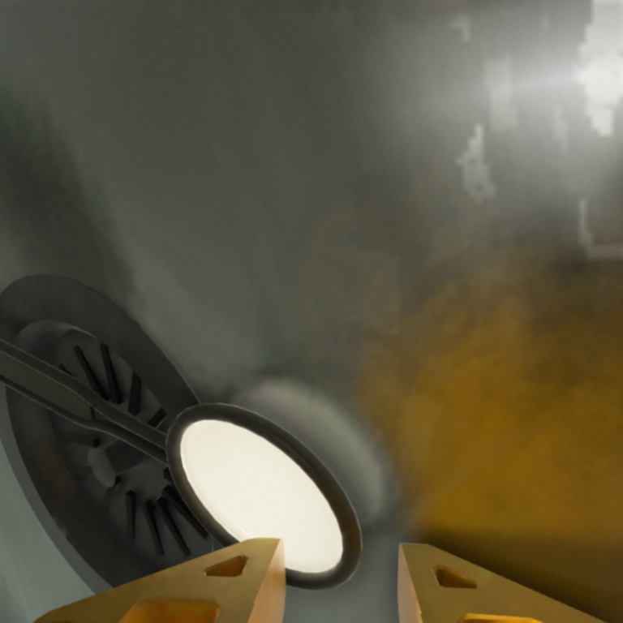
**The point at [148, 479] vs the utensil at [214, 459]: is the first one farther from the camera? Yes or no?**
yes

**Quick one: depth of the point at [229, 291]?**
3.9 inches

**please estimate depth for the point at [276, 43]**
2.9 inches

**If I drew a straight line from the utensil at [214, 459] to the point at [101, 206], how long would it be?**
2.2 inches

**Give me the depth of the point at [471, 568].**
3.1 inches

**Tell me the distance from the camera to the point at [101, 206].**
4.3 inches

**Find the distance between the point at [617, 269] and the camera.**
2.4 inches

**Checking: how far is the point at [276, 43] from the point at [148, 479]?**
5.1 inches

